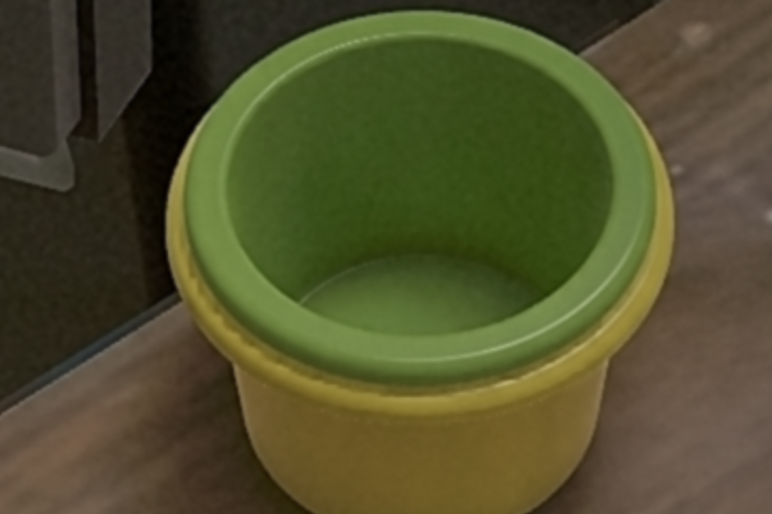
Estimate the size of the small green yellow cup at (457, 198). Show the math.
Actual size ≈ 5.1 cm
Opposite edges: (183, 198), (656, 198)
Apparent size = 656 - 183 = 473 px
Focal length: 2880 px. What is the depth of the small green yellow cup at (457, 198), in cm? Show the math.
Distance from the camera = focal length × actual size / apparent size = 2880 × 5.1 / 473 = 31.1 cm
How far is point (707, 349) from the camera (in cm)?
34.6
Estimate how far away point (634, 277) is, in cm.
30.5
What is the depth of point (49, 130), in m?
0.145
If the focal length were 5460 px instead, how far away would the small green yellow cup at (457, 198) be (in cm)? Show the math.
Distance from the camera = focal length × actual size / apparent size = 5460 × 5.1 / 473 = 58.9 cm
